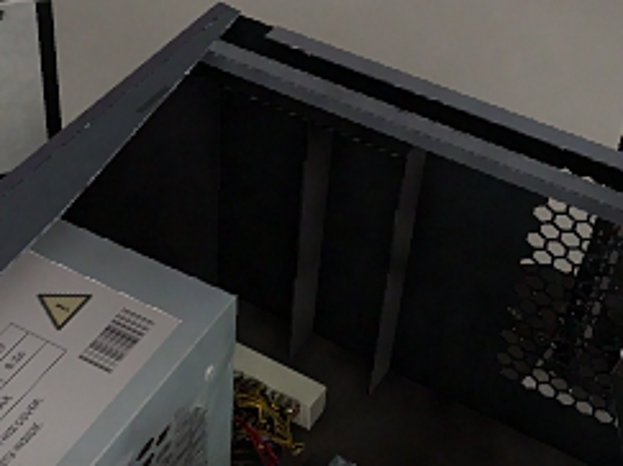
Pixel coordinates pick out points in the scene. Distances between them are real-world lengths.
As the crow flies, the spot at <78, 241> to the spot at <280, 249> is 17.2 cm.
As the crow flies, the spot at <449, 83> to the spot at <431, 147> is 163.9 cm.
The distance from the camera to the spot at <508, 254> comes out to 50.6 cm.
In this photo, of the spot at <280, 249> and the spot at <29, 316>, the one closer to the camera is the spot at <29, 316>.
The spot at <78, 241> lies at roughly 41.5 cm from the camera.
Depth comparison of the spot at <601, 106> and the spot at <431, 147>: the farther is the spot at <601, 106>.
